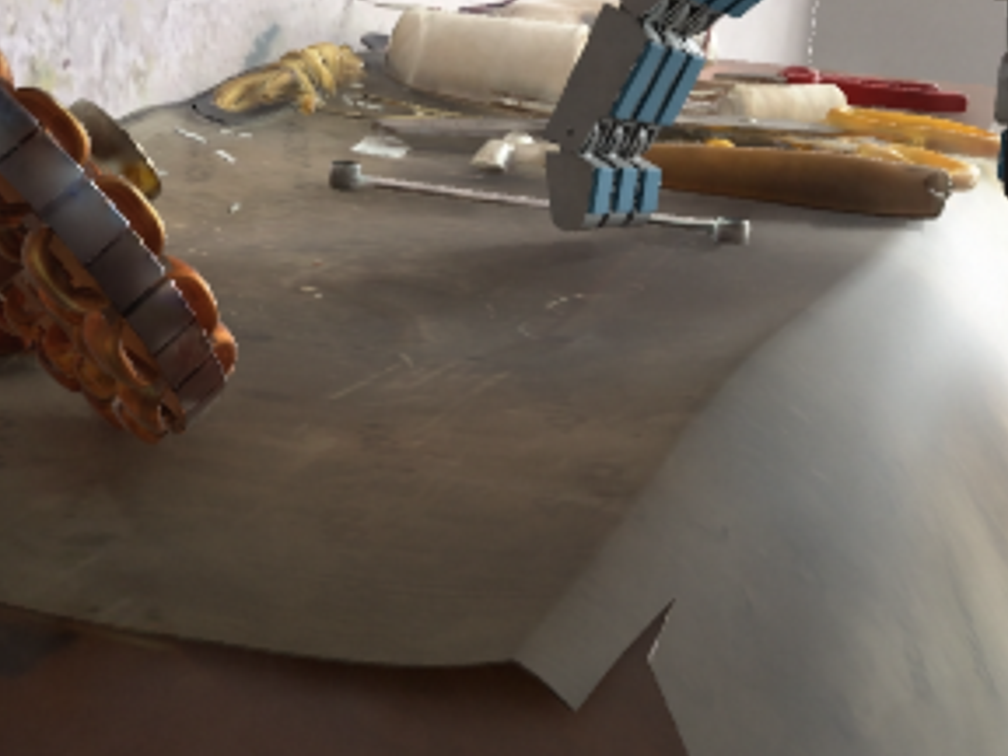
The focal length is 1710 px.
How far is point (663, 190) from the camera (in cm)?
87.2
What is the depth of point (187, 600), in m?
0.368
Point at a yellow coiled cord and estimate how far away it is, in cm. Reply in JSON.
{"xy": [253, 89], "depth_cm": 91.1}
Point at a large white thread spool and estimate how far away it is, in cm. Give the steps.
Position in the image: (428, 47)
Endpoints: (479, 108), (489, 17)
Apparent size = sqrt((489 - 479)^2 + (108 - 17)^2) = 92 px
Actual size: about 5.3 cm
Depth = focal length * actual size / apparent size = 1710 * 5.3 / 92 = 98.5 cm
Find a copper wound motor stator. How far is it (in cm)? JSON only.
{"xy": [29, 173], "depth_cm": 37.4}
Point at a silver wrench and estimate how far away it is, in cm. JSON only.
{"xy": [344, 173], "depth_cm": 80.3}
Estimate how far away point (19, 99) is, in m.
0.380
